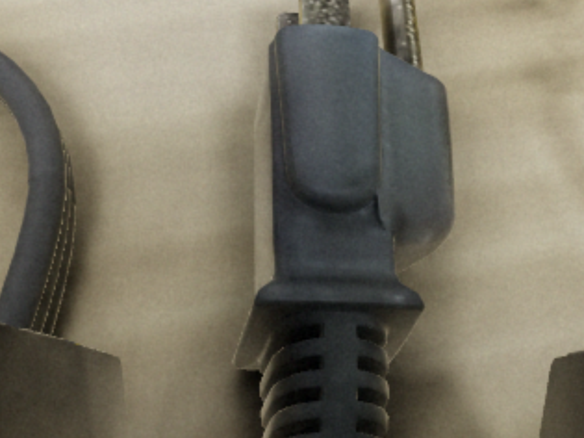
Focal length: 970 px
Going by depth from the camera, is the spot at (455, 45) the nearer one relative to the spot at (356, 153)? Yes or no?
No.
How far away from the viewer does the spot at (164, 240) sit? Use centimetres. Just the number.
12.5
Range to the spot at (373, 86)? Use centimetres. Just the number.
11.0
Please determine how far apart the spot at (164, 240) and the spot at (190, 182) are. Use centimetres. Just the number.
0.9
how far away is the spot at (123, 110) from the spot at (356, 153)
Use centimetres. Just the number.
4.3
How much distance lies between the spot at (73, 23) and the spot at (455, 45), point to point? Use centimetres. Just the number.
5.7
